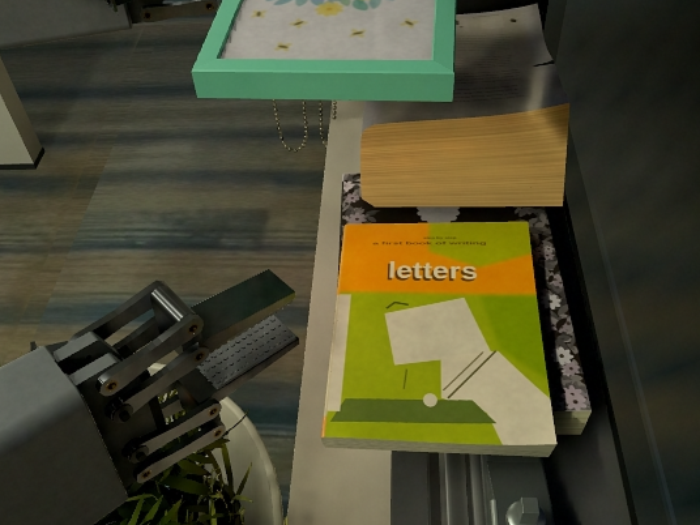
Give the depth of point (285, 367) relative to the camera.
Answer:
1627 mm.
Give the depth of point (573, 460) relative to the camera.
Answer:
376 mm.
Give the depth of point (474, 408) relative to the camera.
Answer:
360 mm.
Give the depth of point (28, 392) relative to the camera.
Answer:
291 mm.
Give the depth of point (327, 72) relative to the camera.
Answer:
365 mm.
Give the depth of point (179, 304) relative to the camera.
Answer:
326 mm.
Please report the distance between the lens and point (42, 264).
Answer:
1903 mm.
